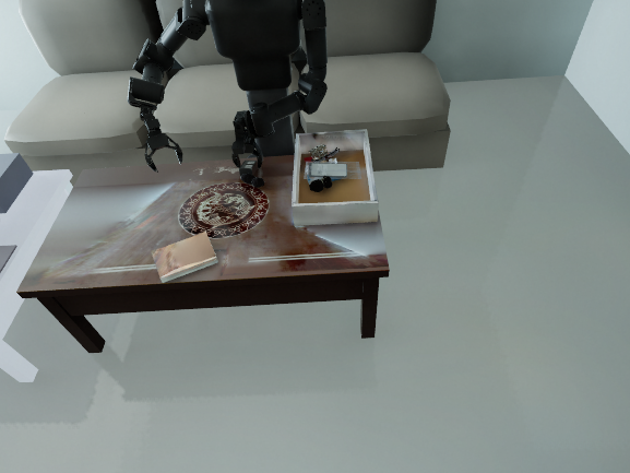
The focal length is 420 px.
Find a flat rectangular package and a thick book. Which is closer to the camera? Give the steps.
Flat rectangular package: at (335, 170), depth ≈ 185.7 cm
Thick book: at (169, 261), depth ≈ 157.4 cm
Comparison: 157.4 < 185.7
Closer: thick book
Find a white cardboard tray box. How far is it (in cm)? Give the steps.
Position in the image: (360, 203)
Endpoints: (292, 180), (373, 175)
Span in the image = √((373 − 292)² + (180 − 175)²) = 81 px
True span ≈ 32.8 cm
Depth = focal length × true span ÷ span in the image = 420 × 32.8 ÷ 81 = 170.1 cm
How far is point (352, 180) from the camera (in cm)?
186.6
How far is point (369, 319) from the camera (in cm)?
181.2
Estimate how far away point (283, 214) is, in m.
1.759
